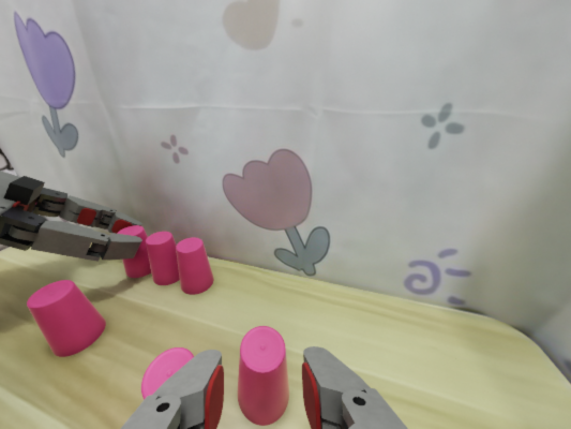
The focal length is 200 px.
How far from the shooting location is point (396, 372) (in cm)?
26.4

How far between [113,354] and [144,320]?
0.05 meters

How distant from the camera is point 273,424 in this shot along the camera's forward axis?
0.674 feet

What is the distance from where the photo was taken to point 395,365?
27.1 centimetres

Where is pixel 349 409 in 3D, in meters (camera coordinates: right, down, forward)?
(0.028, 0.092, 0.098)

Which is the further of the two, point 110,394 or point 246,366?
point 110,394

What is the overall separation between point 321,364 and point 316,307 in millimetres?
207

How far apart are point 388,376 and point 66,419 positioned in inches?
14.01

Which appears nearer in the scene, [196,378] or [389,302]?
[196,378]

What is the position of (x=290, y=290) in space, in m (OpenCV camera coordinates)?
(0.002, 0.137, 0.362)

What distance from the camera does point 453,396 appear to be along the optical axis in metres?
0.25

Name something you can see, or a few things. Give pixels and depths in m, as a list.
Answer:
- pink cup (266, 373): 0.172 m

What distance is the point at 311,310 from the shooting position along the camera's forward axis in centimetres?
32.9

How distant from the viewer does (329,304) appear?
34.3cm

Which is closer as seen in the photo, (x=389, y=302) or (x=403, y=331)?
(x=403, y=331)

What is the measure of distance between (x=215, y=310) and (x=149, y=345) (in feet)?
0.31

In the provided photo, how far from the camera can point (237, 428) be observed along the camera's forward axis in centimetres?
19.8

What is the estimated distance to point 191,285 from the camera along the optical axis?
32.4 cm
